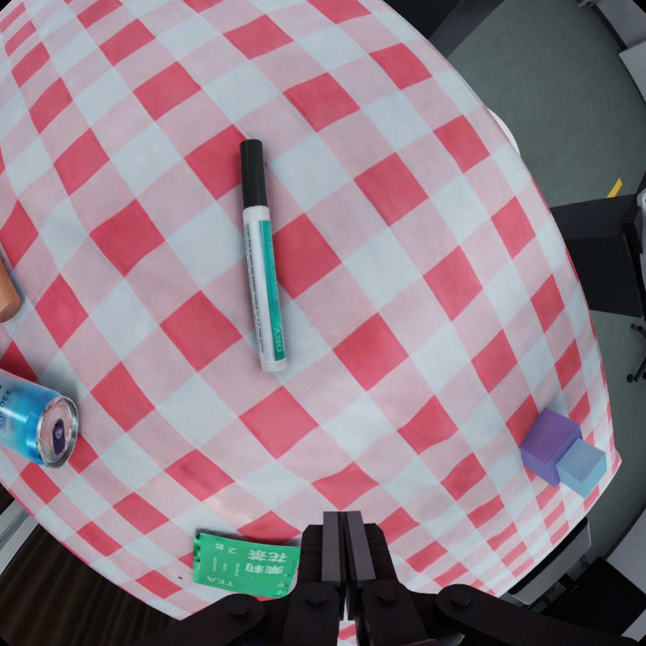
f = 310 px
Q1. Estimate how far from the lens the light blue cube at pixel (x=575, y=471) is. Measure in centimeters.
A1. Somewhere near 18.2 cm.

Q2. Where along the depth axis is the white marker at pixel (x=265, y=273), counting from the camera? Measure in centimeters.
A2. Looks like 17.5 cm.

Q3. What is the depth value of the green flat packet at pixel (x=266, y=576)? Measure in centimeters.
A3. About 21.5 cm.

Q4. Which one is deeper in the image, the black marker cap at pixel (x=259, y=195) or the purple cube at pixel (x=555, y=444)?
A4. The purple cube, I'd say.

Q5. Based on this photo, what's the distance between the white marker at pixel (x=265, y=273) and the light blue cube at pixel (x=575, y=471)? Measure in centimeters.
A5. About 29.6 cm.

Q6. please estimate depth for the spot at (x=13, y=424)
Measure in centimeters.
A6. It's 11.9 cm away.

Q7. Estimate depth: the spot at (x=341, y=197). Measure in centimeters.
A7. It's roughly 19.3 cm from the lens.

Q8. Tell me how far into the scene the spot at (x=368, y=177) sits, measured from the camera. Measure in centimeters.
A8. Looks like 19.2 cm.

